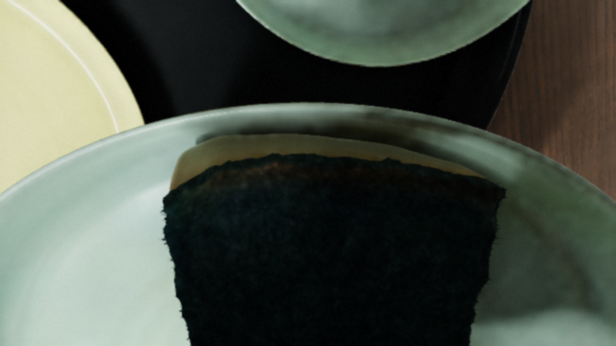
**Question:** between the spot at (7, 76) and the spot at (548, 8) which is further from camera
1. the spot at (7, 76)
2. the spot at (548, 8)
**Answer:** 2. the spot at (548, 8)

**Question:** Would you say the spot at (87, 14) lies more than 30 cm from where the camera is?
1. No
2. Yes
**Answer:** 1. No

**Question:** What's the depth of the spot at (35, 276) in this frame?
1. 9 cm
2. 6 cm
**Answer:** 1. 9 cm

**Question:** The spot at (184, 5) or the spot at (64, 237), which one's closer?
1. the spot at (184, 5)
2. the spot at (64, 237)
**Answer:** 2. the spot at (64, 237)

**Question:** How far does the spot at (301, 271) lie from the point of view of this shot?
1. 6 cm
2. 3 cm
**Answer:** 1. 6 cm

